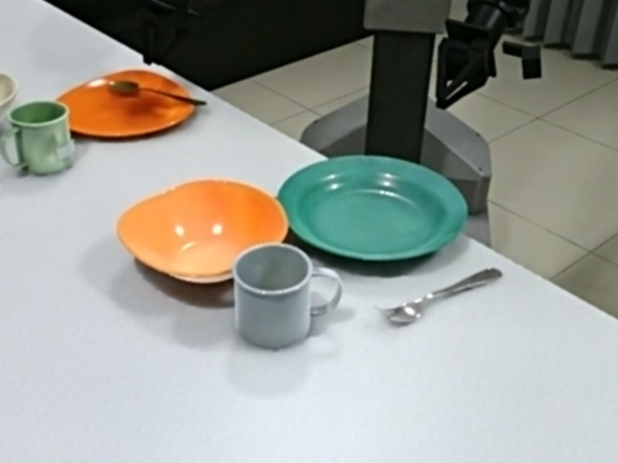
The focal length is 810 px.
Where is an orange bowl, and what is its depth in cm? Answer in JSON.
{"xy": [169, 224], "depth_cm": 103.8}
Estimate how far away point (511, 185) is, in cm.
260.1
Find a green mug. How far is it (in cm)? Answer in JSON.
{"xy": [44, 148], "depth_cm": 116.5}
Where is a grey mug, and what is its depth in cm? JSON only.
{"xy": [273, 282], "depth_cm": 93.3}
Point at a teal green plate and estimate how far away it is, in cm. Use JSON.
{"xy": [322, 194], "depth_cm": 112.7}
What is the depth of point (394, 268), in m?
1.007
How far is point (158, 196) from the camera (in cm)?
103.5
